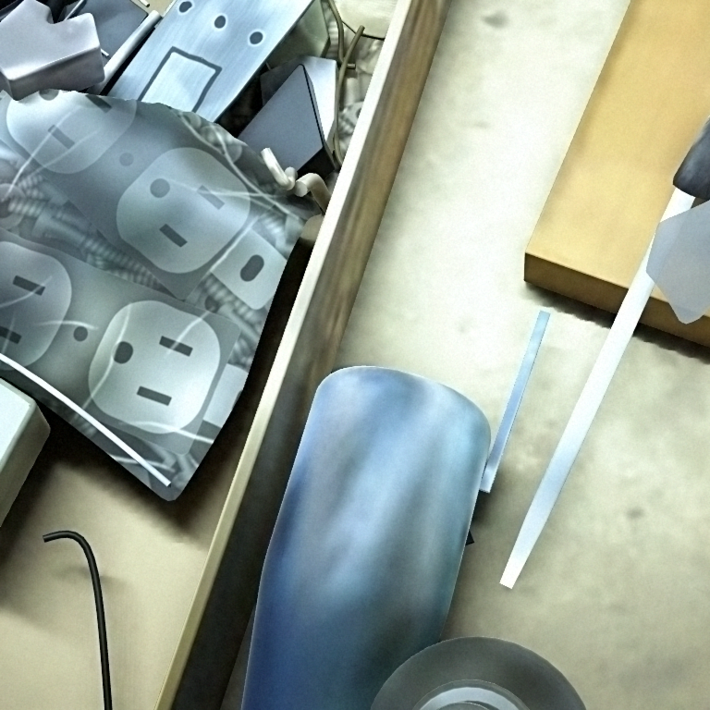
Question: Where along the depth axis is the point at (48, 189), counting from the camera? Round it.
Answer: ~28 cm

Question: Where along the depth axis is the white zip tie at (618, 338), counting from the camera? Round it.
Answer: ~27 cm

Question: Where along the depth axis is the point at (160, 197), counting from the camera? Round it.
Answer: ~28 cm

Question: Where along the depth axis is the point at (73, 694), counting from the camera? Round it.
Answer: ~27 cm

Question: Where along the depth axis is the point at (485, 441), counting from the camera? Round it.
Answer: ~26 cm

